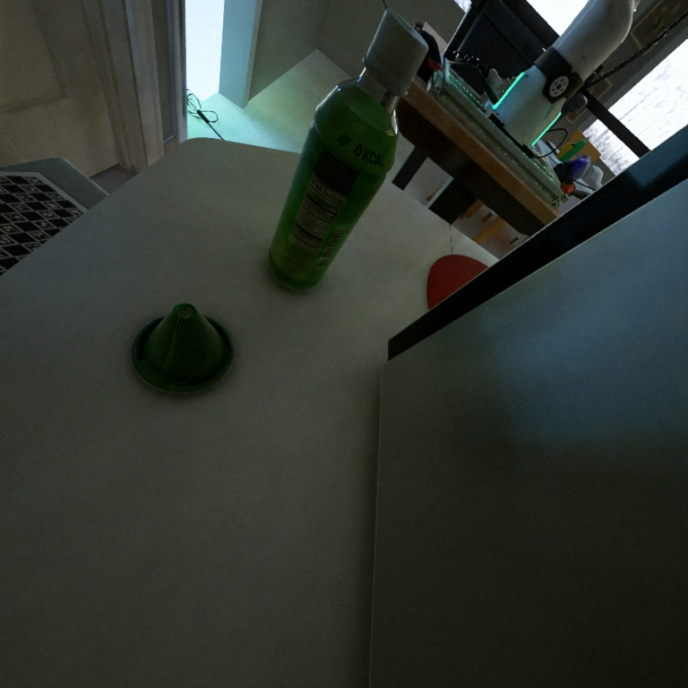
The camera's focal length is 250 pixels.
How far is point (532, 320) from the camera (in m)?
0.140
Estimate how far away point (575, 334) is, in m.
0.119
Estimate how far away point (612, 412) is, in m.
0.099
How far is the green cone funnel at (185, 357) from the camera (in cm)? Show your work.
True span ≈ 7.0 cm
Opposite edges: (159, 316), (206, 389)
Span in the image = sqrt((206 - 159)^2 + (389 - 316)^2) = 87 px
Distance = focal length * true span / span in the image = 250 * 7.0 / 87 = 20.1 cm
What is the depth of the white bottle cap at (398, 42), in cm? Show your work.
True span ≈ 3.0 cm
Opposite edges: (376, 31), (424, 56)
Span in the image = sqrt((424 - 376)^2 + (56 - 31)^2) = 54 px
Distance = focal length * true span / span in the image = 250 * 3.0 / 54 = 13.9 cm
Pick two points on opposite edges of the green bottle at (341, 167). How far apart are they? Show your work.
True span ≈ 6.5 cm
Opposite edges: (300, 154), (383, 182)
Span in the image = sqrt((383 - 300)^2 + (182 - 154)^2) = 88 px
